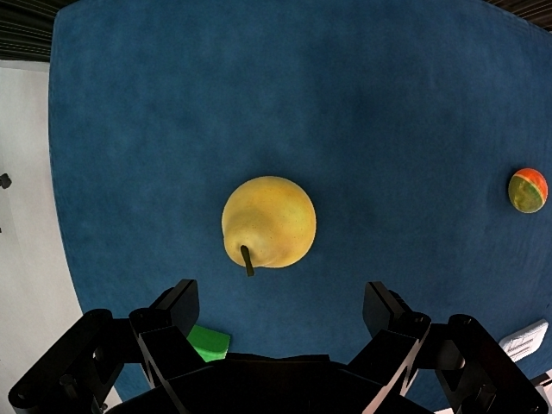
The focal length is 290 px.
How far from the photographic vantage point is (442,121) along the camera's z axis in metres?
0.232

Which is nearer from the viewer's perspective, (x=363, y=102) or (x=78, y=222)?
(x=363, y=102)

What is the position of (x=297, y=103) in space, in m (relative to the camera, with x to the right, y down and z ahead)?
(0.019, -0.088, 0.233)

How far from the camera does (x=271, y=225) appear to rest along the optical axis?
0.183 m

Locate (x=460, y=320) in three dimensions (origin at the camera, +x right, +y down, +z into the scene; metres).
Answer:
(0.067, 0.041, 0.083)

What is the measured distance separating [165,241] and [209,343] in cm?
11.9

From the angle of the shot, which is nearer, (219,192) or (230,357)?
(230,357)

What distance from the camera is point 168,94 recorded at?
23.1 cm

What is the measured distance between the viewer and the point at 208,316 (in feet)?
0.968

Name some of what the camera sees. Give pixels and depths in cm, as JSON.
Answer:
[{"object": "white rectangular slab", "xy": [518, 340], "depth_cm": 29.2}, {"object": "yellow pear", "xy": [277, 228], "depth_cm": 18.5}]

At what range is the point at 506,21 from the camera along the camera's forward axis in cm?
19.4

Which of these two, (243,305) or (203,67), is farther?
(243,305)

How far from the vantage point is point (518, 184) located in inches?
8.59

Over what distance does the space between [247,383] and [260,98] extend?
0.217m

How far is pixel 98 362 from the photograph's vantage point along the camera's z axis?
86mm

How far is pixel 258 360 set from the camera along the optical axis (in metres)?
0.074

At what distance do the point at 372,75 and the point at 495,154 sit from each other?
0.160 m

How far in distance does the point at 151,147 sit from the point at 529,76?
0.414 metres
